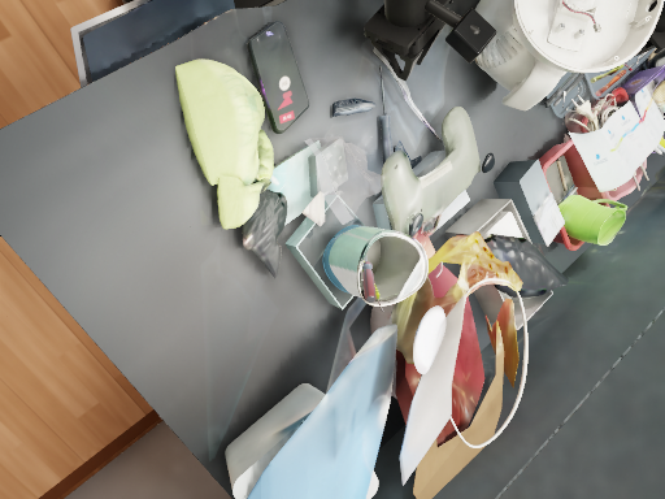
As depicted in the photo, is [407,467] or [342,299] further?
[342,299]

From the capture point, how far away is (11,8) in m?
1.062

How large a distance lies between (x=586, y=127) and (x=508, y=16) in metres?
0.286

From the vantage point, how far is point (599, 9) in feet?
1.919

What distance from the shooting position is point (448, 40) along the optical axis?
1.716 ft

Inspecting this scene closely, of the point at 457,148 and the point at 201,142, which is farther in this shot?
the point at 457,148

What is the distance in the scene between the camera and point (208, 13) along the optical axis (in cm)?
60.5

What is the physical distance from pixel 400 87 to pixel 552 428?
1.739 ft

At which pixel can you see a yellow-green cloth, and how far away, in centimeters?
(209, 100), 54.0 centimeters

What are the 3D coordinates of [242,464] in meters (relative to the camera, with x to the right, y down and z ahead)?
(-0.112, 0.268, 0.567)

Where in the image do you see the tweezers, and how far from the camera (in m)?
(405, 90), 0.679 m

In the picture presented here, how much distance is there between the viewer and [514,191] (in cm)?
75.3

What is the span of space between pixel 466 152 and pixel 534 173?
15.3 cm

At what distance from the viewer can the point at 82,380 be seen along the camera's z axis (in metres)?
1.212

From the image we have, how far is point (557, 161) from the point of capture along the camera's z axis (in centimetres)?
82.5

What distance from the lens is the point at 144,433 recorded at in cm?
121.7

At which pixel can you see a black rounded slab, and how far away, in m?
(286,96), 0.594 m

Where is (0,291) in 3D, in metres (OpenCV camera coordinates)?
(-0.812, 0.103, 1.112)

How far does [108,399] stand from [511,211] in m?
1.139

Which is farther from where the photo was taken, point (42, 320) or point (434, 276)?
point (42, 320)
